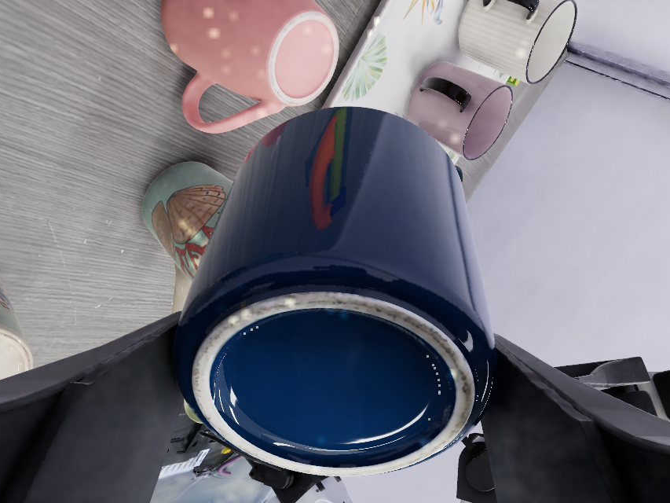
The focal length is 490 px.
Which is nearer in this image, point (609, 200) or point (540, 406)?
point (540, 406)

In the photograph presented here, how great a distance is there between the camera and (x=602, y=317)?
2.620ft

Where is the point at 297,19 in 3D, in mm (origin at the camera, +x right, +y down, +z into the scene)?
(-22, -134, 284)

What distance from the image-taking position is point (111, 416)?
0.097 metres

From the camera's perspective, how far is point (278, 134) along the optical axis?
6.43 inches

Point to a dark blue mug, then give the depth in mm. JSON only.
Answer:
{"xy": [314, 328], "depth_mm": 114}

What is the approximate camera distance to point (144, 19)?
326 millimetres

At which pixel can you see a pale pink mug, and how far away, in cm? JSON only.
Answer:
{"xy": [471, 106], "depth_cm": 51.9}

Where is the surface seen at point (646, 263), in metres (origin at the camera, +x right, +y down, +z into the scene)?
(0.493, 0.019, 0.782)

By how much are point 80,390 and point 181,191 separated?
309 mm

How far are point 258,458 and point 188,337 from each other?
0.047 meters

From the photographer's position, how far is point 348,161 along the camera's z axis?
0.440 feet

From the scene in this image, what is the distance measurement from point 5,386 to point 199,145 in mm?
353

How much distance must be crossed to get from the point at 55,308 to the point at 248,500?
671 millimetres

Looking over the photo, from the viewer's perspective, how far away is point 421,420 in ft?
0.429

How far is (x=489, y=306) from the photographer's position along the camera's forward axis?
887 mm

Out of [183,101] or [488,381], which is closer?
[488,381]

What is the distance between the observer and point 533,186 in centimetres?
88.4

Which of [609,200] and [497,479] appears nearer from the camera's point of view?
[497,479]
